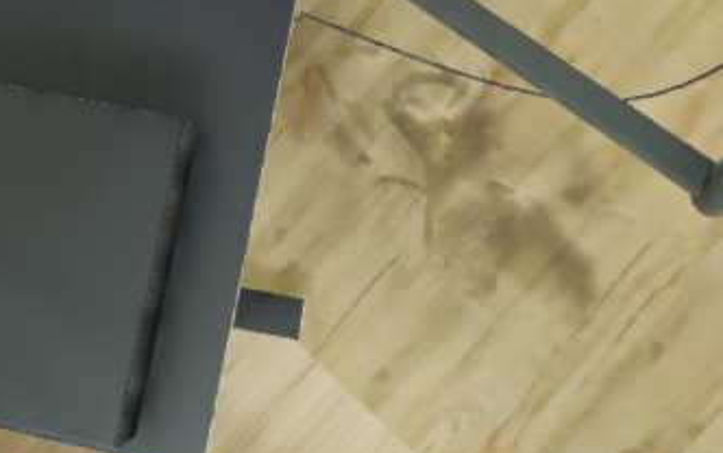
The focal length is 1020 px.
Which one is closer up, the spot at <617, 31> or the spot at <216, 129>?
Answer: the spot at <216, 129>
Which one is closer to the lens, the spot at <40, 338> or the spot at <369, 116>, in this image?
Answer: the spot at <40, 338>
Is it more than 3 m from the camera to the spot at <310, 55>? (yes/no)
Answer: no
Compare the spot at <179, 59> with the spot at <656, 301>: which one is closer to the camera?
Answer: the spot at <179, 59>
